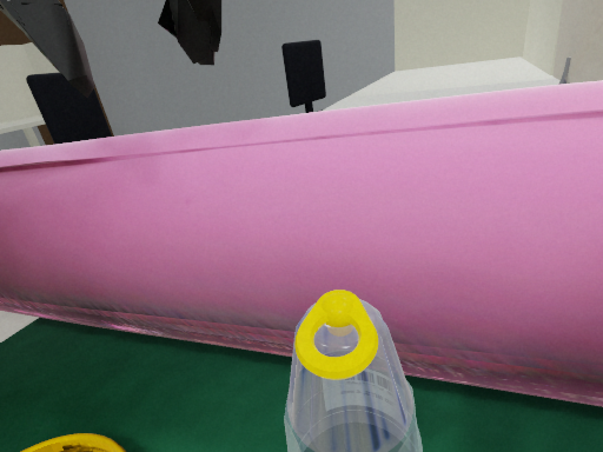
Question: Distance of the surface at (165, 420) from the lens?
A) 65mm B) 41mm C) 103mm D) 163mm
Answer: D

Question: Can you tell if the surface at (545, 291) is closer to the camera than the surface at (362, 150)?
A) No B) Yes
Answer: B

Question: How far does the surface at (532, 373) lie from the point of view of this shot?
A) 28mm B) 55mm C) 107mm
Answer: C

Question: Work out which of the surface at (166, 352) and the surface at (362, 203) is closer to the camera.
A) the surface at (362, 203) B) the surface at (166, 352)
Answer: A

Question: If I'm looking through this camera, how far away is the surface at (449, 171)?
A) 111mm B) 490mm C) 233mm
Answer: A

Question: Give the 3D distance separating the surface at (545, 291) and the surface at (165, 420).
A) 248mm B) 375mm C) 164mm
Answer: C

